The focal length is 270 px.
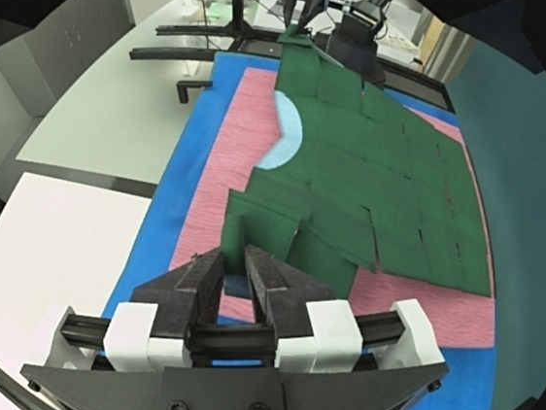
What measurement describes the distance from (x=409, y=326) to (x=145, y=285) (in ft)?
0.322

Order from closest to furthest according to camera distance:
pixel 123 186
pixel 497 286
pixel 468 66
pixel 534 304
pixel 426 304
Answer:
pixel 426 304 → pixel 534 304 → pixel 497 286 → pixel 468 66 → pixel 123 186

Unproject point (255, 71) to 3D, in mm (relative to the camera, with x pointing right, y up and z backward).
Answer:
(-27, 243, -443)

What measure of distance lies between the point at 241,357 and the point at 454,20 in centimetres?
9.5

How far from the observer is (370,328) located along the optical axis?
0.084m

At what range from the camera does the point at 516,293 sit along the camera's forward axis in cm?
35.2

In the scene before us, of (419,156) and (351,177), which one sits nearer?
(351,177)

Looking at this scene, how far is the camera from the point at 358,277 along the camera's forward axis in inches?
10.90

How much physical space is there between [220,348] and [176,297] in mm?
22

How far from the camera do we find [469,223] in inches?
12.87

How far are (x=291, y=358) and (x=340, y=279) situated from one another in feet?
0.498

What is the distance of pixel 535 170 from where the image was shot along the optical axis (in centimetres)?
36.6

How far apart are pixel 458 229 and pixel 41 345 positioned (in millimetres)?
433

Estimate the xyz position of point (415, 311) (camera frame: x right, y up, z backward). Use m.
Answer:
(0.056, -0.039, -0.088)

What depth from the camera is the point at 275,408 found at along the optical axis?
0.042 metres

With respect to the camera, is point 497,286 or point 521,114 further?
point 521,114

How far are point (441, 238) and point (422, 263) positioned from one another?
2.73 inches

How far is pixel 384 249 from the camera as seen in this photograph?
0.795ft

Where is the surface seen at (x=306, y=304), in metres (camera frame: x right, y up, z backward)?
(0.012, -0.033, -0.084)

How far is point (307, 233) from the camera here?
0.198m

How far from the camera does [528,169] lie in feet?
1.278

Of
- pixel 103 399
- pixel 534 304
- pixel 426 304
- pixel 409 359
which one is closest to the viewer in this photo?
pixel 103 399

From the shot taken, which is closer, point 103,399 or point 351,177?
point 103,399
